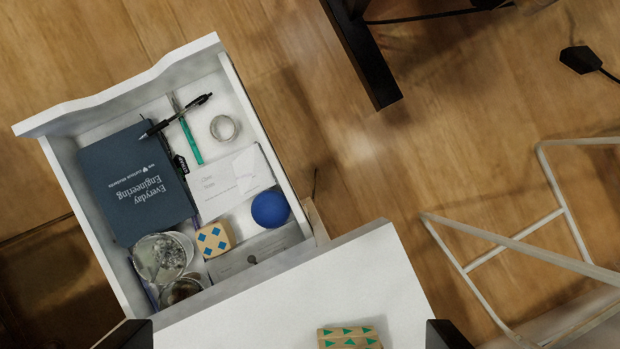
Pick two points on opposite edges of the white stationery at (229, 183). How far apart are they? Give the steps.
Real size ≈ 8.1 cm
Edges: (220, 160), (239, 204)
Size in the image = √((239 − 220)² + (204 − 160)²) = 48 px
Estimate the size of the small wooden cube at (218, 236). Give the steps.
Real size ≈ 6.1 cm
Edges: (198, 247), (233, 229)
Size in the image = √((233 − 198)² + (247 − 229)²) = 39 px
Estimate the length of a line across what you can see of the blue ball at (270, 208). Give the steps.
Real size ≈ 6.2 cm
Edges: (270, 190), (270, 228)
Size in the image = 228 − 190 = 38 px
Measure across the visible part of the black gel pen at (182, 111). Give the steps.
Real size ≈ 14.3 cm
Edges: (138, 140), (212, 92)
Size in the image = √((212 − 138)² + (140 − 92)²) = 88 px
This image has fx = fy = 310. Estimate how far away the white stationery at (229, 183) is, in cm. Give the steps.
Distance from the camera = focal length × real size ÷ size in the image = 310 × 8.1 ÷ 48 = 52.3 cm
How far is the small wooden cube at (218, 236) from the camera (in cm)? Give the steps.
Distance from the camera = focal length × real size ÷ size in the image = 310 × 6.1 ÷ 39 = 48.5 cm
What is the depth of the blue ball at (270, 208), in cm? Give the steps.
Distance from the camera = focal length × real size ÷ size in the image = 310 × 6.2 ÷ 38 = 50.6 cm
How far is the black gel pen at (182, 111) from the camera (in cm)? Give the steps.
Distance from the camera = focal length × real size ÷ size in the image = 310 × 14.3 ÷ 88 = 50.4 cm
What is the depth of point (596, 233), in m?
1.088
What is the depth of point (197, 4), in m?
1.022
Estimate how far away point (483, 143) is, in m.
1.067
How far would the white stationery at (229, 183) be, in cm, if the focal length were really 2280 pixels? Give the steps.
Distance from the camera = focal length × real size ÷ size in the image = 2280 × 8.1 ÷ 48 = 384.8 cm
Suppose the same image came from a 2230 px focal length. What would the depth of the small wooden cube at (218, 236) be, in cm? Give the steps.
Distance from the camera = focal length × real size ÷ size in the image = 2230 × 6.1 ÷ 39 = 348.8 cm
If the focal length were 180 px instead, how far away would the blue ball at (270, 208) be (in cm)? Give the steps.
Distance from the camera = focal length × real size ÷ size in the image = 180 × 6.2 ÷ 38 = 29.4 cm
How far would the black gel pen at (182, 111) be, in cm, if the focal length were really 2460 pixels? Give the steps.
Distance from the camera = focal length × real size ÷ size in the image = 2460 × 14.3 ÷ 88 = 399.8 cm
